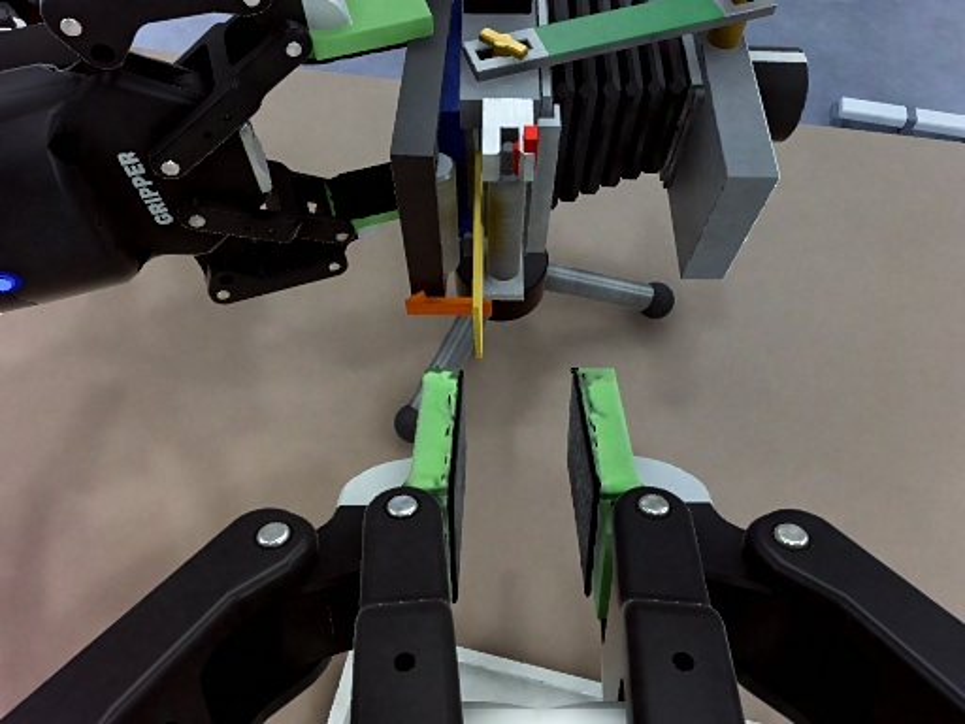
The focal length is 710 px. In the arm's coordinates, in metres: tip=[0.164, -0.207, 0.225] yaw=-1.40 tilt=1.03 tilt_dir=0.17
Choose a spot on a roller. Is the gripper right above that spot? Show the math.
Roller: pixel (507, 253)
Going straight down, the gripper lands at: (497, 593)
Error right in the picture ≈ 0.002 m
Error up in the picture ≈ 0.086 m
Picture right, in the arm's axes = (cos(yaw), sin(yaw)) = (cos(-1.40), sin(-1.40)) = (0.170, -0.985)
Picture up, in the arm's axes = (-sin(yaw), cos(yaw)) = (0.985, 0.170)
Move = error right * picture right + error up * picture up = 0.002 * (0.170, -0.985) + 0.086 * (0.985, 0.170) = (0.085, 0.013) m
Target = tip + move = (0.164, -0.207) + (0.085, 0.013) = (0.249, -0.194) m
Distance to move = sqrt(0.085^2 + 0.013^2) = 0.086 m
Lined up (within 0.02 m)? 0.086 >= 0.02, so no
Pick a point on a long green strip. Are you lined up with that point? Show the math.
Long green strip: pixel (688, 19)
Going straight down, the gripper lands at: (497, 593)
Error right in the picture ≈ 0.057 m
Error up in the picture ≈ 0.138 m
Picture right, in the arm's axes = (cos(yaw), sin(yaw)) = (cos(-1.40), sin(-1.40)) = (0.170, -0.985)
Picture up, in the arm's axes = (-sin(yaw), cos(yaw)) = (0.985, 0.170)
Move = error right * picture right + error up * picture up = 0.057 * (0.170, -0.985) + 0.138 * (0.985, 0.170) = (0.146, -0.033) m
Target = tip + move = (0.164, -0.207) + (0.146, -0.033) = (0.310, -0.240) m
Distance to move = sqrt(0.146^2 + (-0.033)^2) = 0.150 m
Lined up (within 0.02 m)? 0.150 >= 0.02, so no
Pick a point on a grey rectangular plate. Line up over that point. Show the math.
Grey rectangular plate: pixel (711, 225)
Going straight down, the gripper lands at: (497, 593)
Error right in the picture ≈ 0.068 m
Error up in the picture ≈ 0.089 m
Picture right, in the arm's axes = (cos(yaw), sin(yaw)) = (cos(-1.40), sin(-1.40)) = (0.170, -0.985)
Picture up, in the arm's axes = (-sin(yaw), cos(yaw)) = (0.985, 0.170)
Move = error right * picture right + error up * picture up = 0.068 * (0.170, -0.985) + 0.089 * (0.985, 0.170) = (0.099, -0.052) m
Target = tip + move = (0.164, -0.207) + (0.099, -0.052) = (0.263, -0.259) m
Distance to move = sqrt(0.099^2 + (-0.052)^2) = 0.112 m
Lined up before the move (within 0.02 m)? 0.112 >= 0.02, so no
